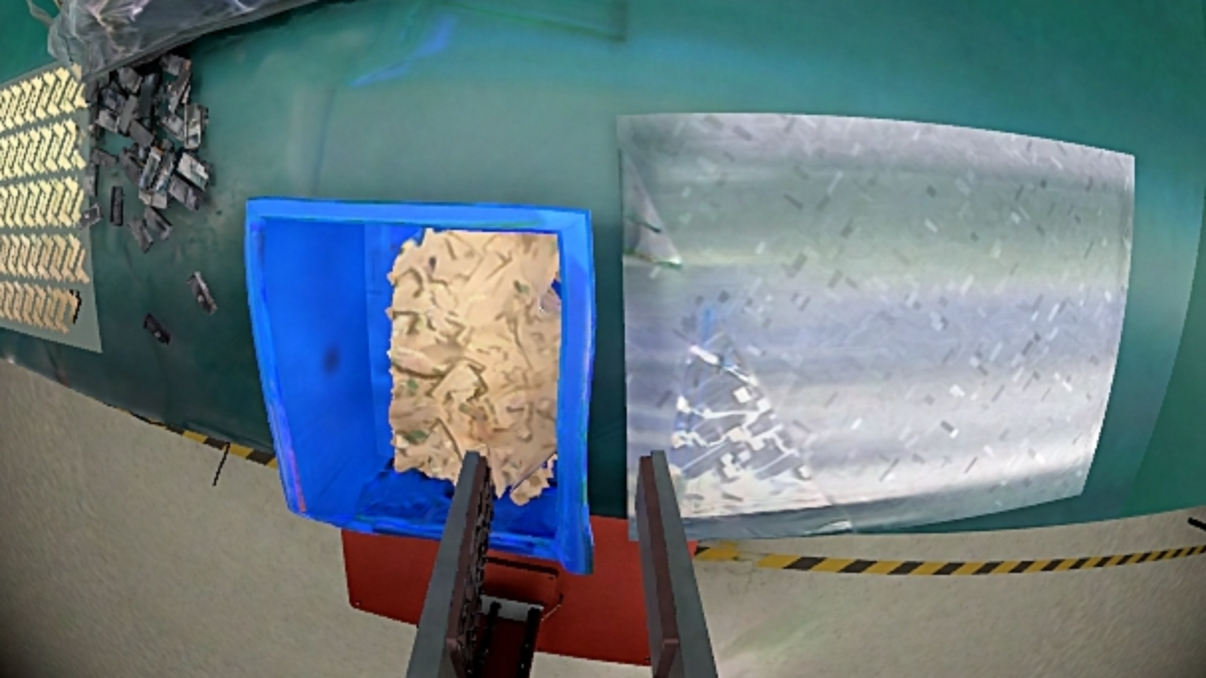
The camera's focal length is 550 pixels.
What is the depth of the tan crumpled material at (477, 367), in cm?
21.7
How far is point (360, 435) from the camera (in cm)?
21.9
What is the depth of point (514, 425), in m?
0.21
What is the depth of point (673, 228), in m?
0.20
